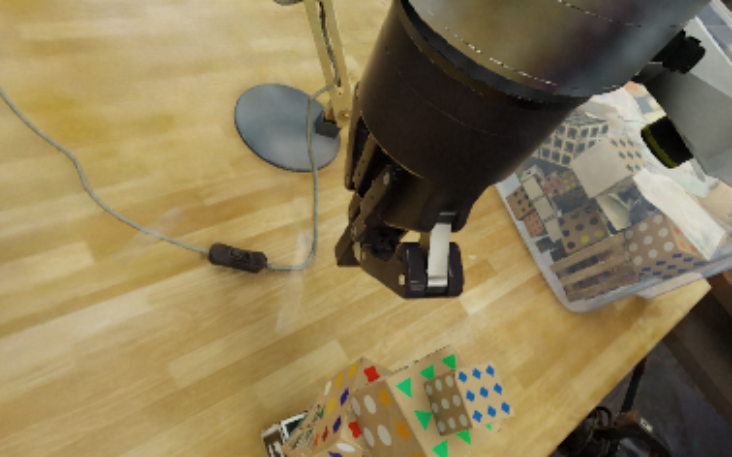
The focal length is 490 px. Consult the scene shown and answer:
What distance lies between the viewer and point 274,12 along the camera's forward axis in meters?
0.765

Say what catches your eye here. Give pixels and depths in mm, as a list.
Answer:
- black switch (215,252): 488 mm
- mixed colour puzzle cube (332,426): 316 mm

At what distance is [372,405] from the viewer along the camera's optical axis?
285 millimetres

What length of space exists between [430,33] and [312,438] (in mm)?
292

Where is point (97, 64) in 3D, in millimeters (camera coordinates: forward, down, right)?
(561, -196, -323)

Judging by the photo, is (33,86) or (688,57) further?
(33,86)

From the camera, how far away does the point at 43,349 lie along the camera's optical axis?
0.388 meters

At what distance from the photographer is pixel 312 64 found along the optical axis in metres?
0.741

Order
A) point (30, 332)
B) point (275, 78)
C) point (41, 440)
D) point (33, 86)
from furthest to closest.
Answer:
point (275, 78)
point (33, 86)
point (30, 332)
point (41, 440)

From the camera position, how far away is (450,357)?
29.6 cm

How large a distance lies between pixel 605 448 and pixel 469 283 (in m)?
0.262

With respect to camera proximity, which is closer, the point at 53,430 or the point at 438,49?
the point at 438,49

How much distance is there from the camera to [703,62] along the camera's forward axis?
171 mm

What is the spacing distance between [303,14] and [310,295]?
501 mm

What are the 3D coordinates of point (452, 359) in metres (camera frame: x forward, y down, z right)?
(0.296, 0.079, 0.051)

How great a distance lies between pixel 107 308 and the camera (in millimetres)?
428

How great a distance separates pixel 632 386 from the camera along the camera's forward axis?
0.704 m

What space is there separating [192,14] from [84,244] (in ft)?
1.302
